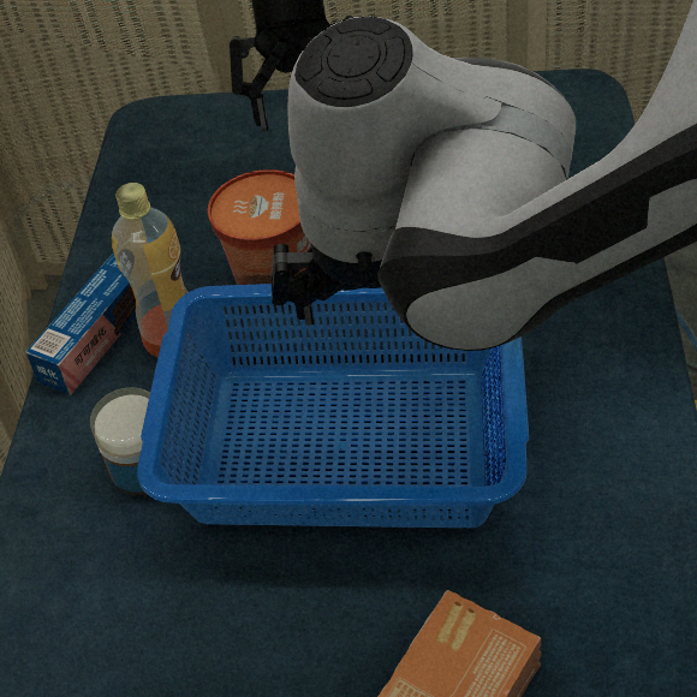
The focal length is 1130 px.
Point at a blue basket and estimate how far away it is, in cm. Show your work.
Location: (496, 363)
Edges: (147, 402), (527, 408)
Apparent size = sqrt((527 - 147)**2 + (408 - 402)**2) = 380 px
Real size ~ 35.8 cm
Depth = focal length * real size / apparent size = 1130 * 35.8 / 380 = 106.5 cm
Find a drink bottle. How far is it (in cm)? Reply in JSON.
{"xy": [154, 284], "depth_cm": 120.8}
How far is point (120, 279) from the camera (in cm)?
132.2
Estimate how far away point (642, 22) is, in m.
1.955
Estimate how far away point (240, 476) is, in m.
1.150
